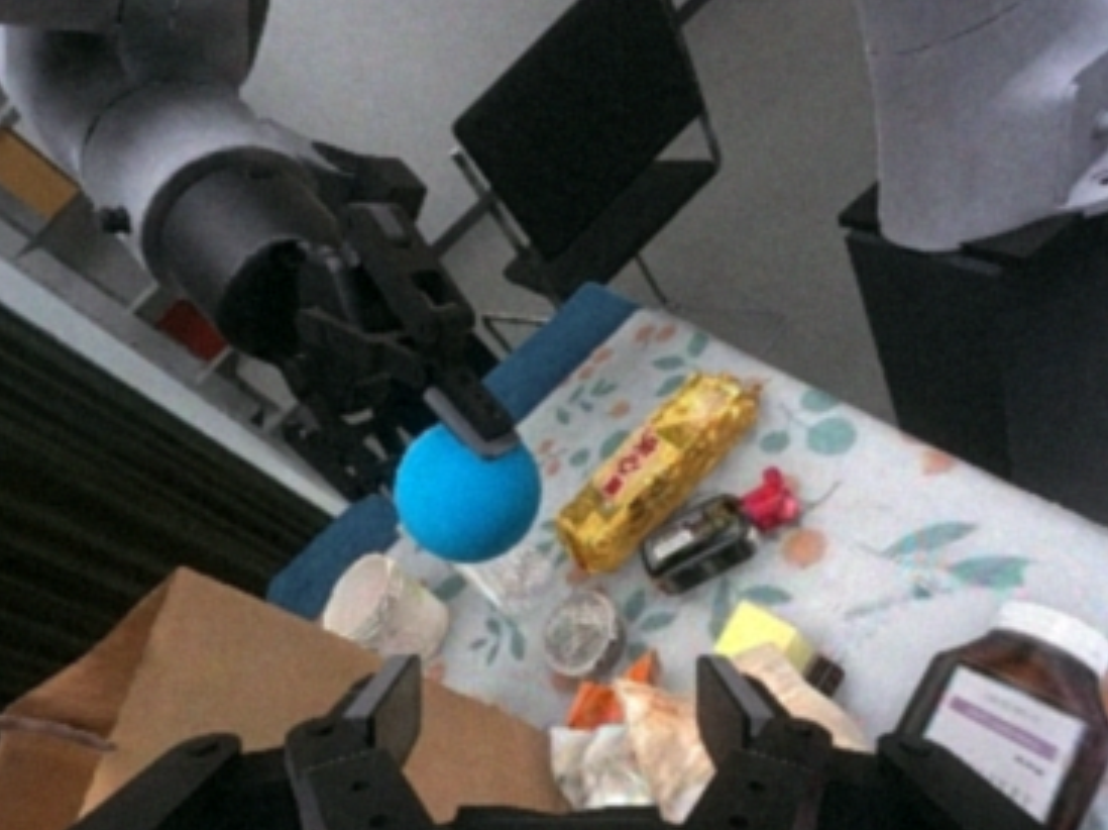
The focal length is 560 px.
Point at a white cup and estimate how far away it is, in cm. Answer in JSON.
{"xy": [373, 619], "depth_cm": 43.3}
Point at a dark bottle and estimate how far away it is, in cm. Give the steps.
Position in the image: (676, 571)
Edges: (646, 572), (750, 517)
Size in pixels = √((750 - 646)² + (572 - 517)²) = 118 px
Real size ≈ 7.6 cm
Depth = focal length × real size / size in pixels = 560 × 7.6 / 118 = 36.1 cm
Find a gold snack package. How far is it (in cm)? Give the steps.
Position in the image: (613, 510)
Edges: (571, 557), (741, 379)
Size in pixels = √((741 - 571)² + (557 - 379)²) = 246 px
Real size ≈ 19.5 cm
Depth = focal length × real size / size in pixels = 560 × 19.5 / 246 = 44.4 cm
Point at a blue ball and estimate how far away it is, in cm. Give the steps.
Position in the image: (455, 498)
Edges: (397, 481), (538, 514)
Size in pixels = √((538 - 397)² + (514 - 481)²) = 145 px
Real size ≈ 5.8 cm
Depth = focal length × real size / size in pixels = 560 × 5.8 / 145 = 22.4 cm
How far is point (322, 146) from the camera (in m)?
0.286
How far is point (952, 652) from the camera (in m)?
0.247
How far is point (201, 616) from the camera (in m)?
0.203
